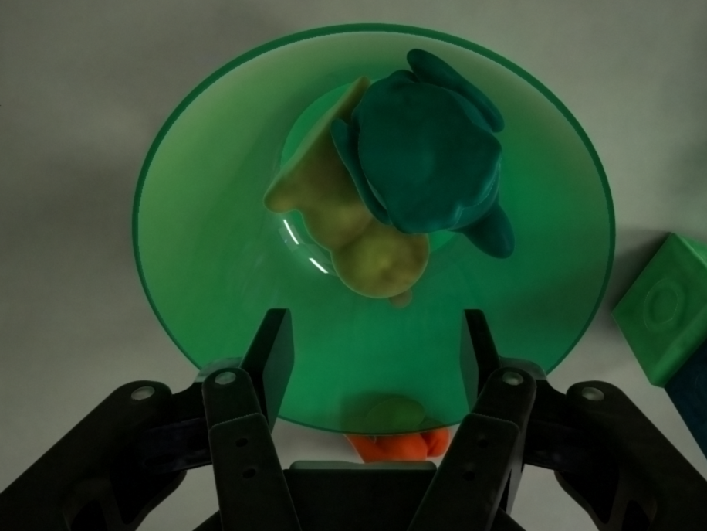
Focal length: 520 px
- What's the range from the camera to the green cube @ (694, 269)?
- It's roughly 23.1 cm from the lens.
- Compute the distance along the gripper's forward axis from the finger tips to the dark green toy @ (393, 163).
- That'd be 0.9 cm.
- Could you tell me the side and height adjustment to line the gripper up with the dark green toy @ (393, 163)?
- Move 0.6 cm right and 5.4 cm up to align with the dark green toy @ (393, 163).
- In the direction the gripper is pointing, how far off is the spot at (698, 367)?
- About 3.1 cm.
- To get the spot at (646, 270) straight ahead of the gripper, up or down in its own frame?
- In the gripper's own frame, the vertical direction toward the spot at (646, 270) is down.
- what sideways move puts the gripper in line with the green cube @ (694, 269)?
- Close to 14.0 cm right.
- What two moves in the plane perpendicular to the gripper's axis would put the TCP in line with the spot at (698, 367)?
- The in-plane displacement from the gripper axis to the spot at (698, 367) amounts to 13.6 cm right and 3.8 cm down.
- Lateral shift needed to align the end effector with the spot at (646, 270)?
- 13.4 cm right, more or less.
